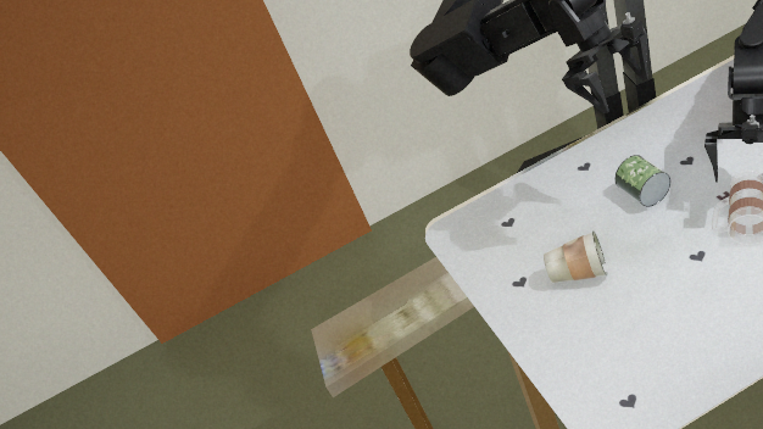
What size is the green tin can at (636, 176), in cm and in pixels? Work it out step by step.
Actual span ≈ 10.5 cm
Edges: (619, 165), (665, 196)
Span in pixels = √((665 - 619)² + (196 - 165)²) = 55 px
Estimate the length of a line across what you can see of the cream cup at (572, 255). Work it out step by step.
Actual span ≈ 7.3 cm
Edges: (568, 241), (580, 280)
Span in pixels = √((580 - 568)² + (280 - 241)²) = 41 px
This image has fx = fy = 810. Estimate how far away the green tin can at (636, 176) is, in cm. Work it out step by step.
Distance = focal length × actual span / span in pixels = 810 × 10.5 / 55 = 154.6 cm
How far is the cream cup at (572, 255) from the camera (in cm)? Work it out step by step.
Distance = focal length × actual span / span in pixels = 810 × 7.3 / 41 = 144.2 cm
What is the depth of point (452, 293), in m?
1.871
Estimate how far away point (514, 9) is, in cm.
135.9
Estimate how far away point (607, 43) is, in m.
1.299
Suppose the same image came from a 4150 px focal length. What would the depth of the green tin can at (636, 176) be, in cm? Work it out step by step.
Distance = focal length × actual span / span in pixels = 4150 × 10.5 / 55 = 792.3 cm
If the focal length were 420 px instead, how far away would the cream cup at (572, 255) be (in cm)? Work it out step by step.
Distance = focal length × actual span / span in pixels = 420 × 7.3 / 41 = 74.8 cm
